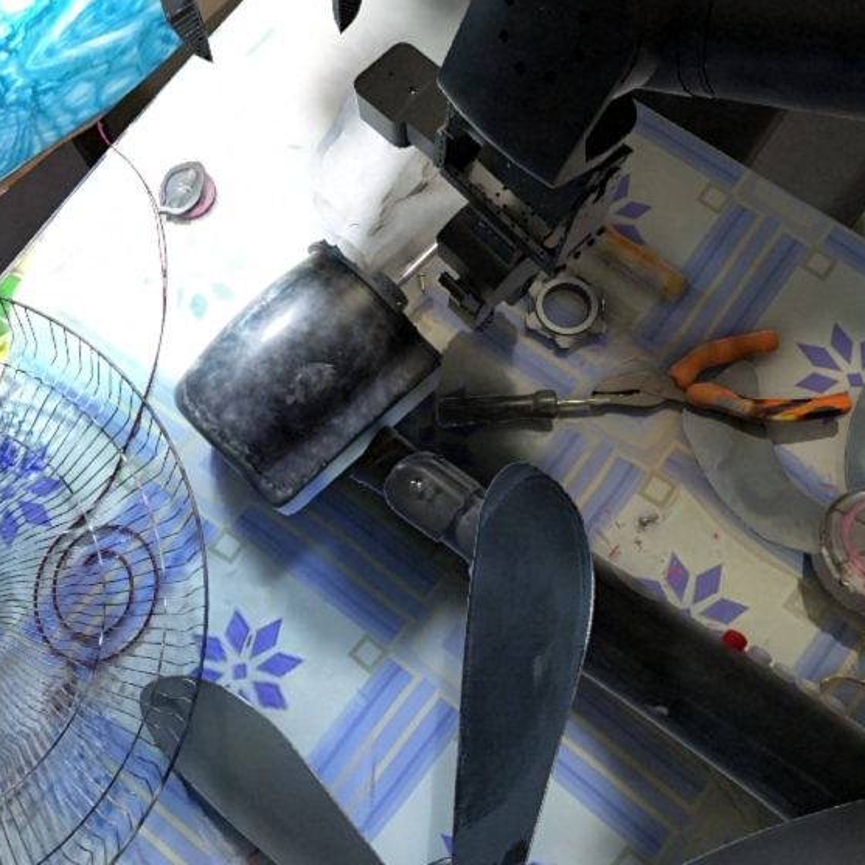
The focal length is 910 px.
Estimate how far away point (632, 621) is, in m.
0.590
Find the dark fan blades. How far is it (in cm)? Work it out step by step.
Position in the image: (531, 705)
Opposite edges: (463, 661), (579, 678)
Apparent size = sqrt((579 - 463)^2 + (678 - 661)^2) = 117 px
Real size: about 7.9 cm
Distance = focal length * real size / apparent size = 910 * 7.9 / 117 = 61.4 cm
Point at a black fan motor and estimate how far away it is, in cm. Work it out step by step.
Position in the image: (305, 426)
Opposite edges: (221, 456), (401, 290)
Apparent size = sqrt((401 - 221)^2 + (456 - 290)^2) = 245 px
Real size: about 18.1 cm
Distance = focal length * real size / apparent size = 910 * 18.1 / 245 = 67.2 cm
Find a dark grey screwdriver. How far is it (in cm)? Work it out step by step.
Position in the image: (472, 407)
Opposite edges: (436, 412), (610, 400)
Apparent size = sqrt((610 - 436)^2 + (412 - 400)^2) = 174 px
Real size: about 13.7 cm
Distance = focal length * real size / apparent size = 910 * 13.7 / 174 = 71.6 cm
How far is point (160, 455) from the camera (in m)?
0.732
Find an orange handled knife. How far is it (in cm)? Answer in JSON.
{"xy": [662, 275], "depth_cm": 72.8}
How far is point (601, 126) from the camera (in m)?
0.442
